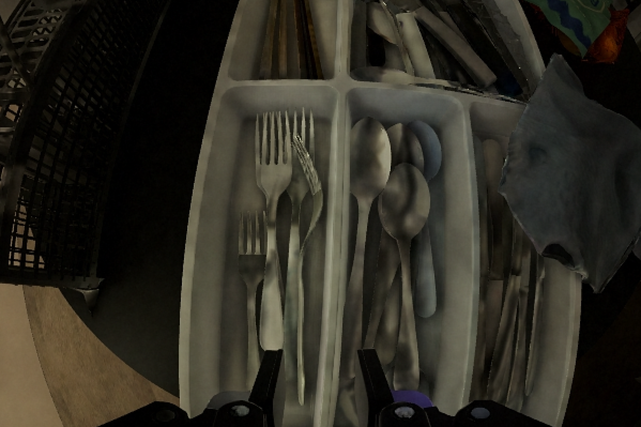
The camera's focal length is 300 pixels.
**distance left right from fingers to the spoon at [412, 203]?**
Right: 6 centimeters

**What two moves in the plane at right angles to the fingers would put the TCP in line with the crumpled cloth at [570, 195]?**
Right: 18 centimeters, up: 7 centimeters

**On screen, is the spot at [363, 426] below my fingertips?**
Yes

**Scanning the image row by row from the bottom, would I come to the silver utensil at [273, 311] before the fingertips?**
No

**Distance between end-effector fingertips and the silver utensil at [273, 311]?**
11 centimeters

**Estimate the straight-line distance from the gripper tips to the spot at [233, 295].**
13 centimeters

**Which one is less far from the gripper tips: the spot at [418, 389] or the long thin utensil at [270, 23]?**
The spot at [418, 389]

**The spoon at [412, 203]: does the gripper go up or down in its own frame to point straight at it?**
Up

